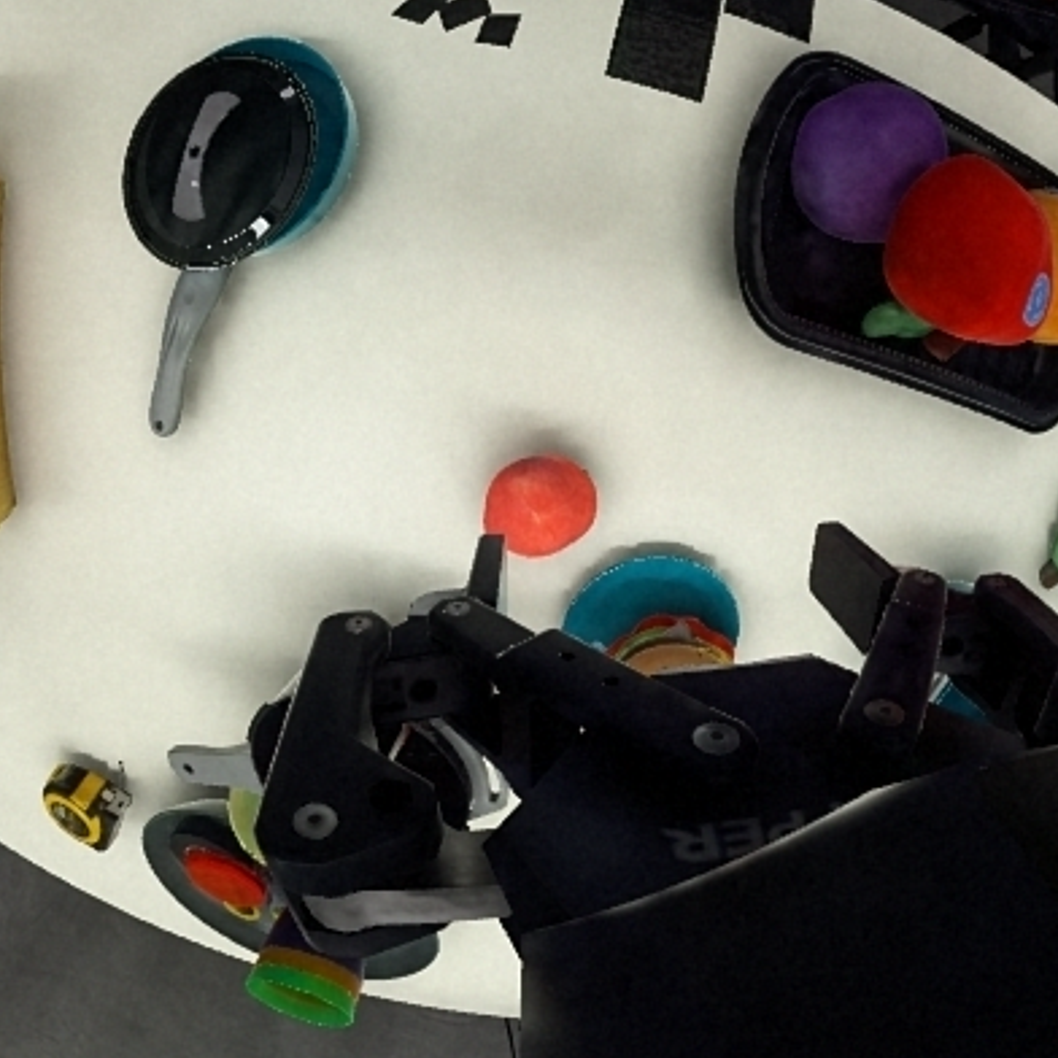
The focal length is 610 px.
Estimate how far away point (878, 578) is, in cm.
12.1
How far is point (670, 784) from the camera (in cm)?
6.9
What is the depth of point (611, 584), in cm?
30.8
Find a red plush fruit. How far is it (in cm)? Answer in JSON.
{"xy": [954, 217], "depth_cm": 17.7}
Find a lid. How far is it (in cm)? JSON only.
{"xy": [179, 182], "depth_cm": 22.6}
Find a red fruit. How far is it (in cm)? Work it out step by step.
Pixel: (524, 497)
Opposite edges: (485, 506), (596, 506)
Apparent size = 596 - 485 = 111 px
True size ~ 5.0 cm
Distance = focal length * true size / apparent size = 610 * 5.0 / 111 = 27.5 cm
